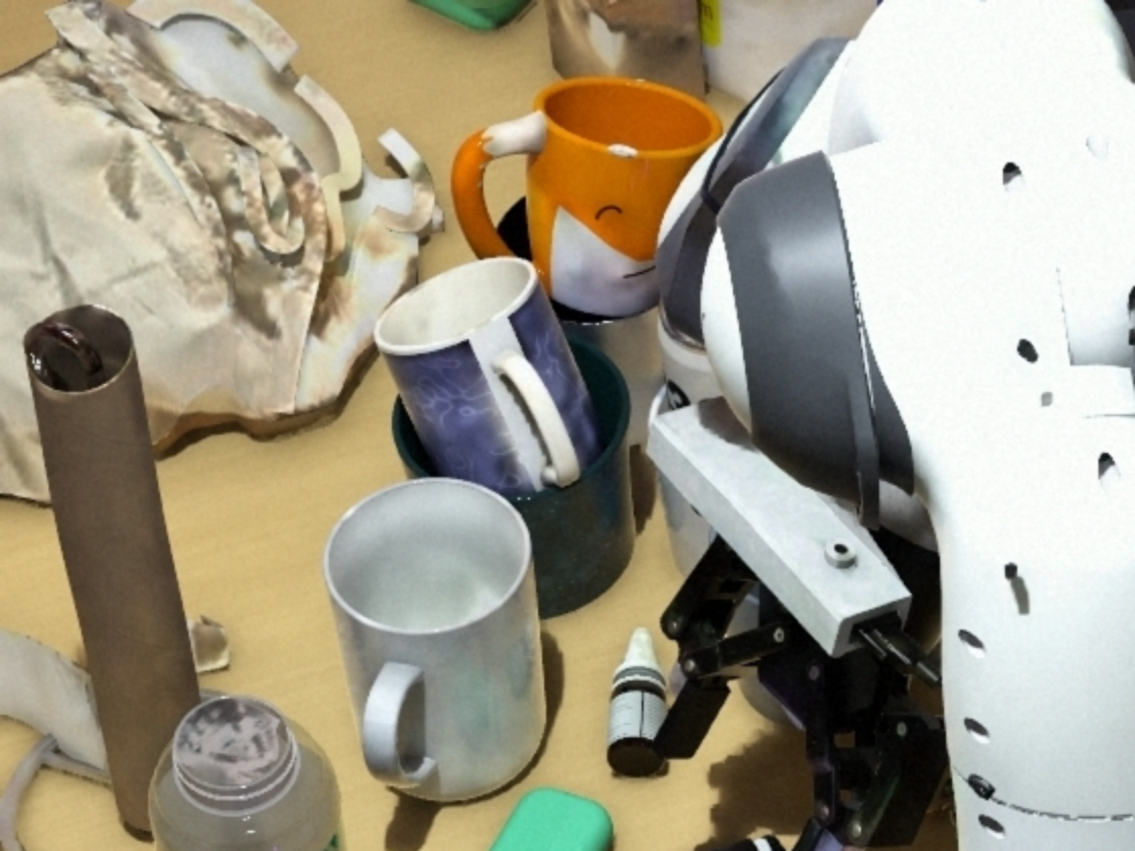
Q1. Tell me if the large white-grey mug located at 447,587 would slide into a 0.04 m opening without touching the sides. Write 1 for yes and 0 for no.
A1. 0

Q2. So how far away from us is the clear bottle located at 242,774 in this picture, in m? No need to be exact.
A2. about 2.6 m

